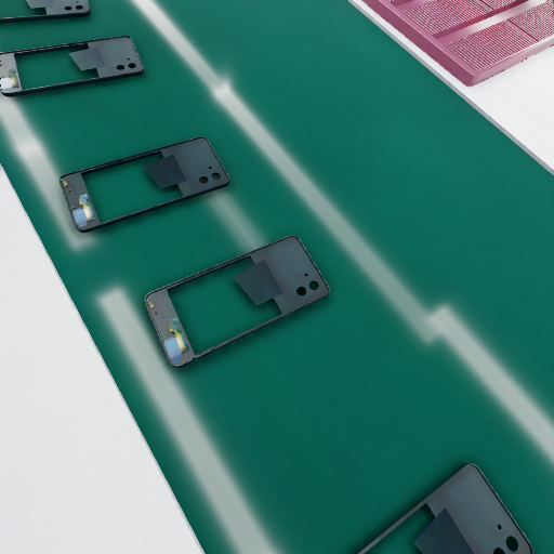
The surface at [36, 487] is less than 40 cm from camera, true?
Options: Yes | No
Yes
Checking: how far is the surface at [194, 411] from my camera right now?
Options: 28 cm | 40 cm | 80 cm | 56 cm
28 cm
Quick one: depth of the surface at [492, 543]?
Options: 26 cm | 16 cm
26 cm
The surface at [210, 79] vs the surface at [431, 346]: how much deeper into the scene is the first?
Options: 3 cm | 5 cm | 12 cm | 7 cm
12 cm
What's the depth of the surface at [43, 173] in this frame?
Options: 23 cm | 36 cm
36 cm
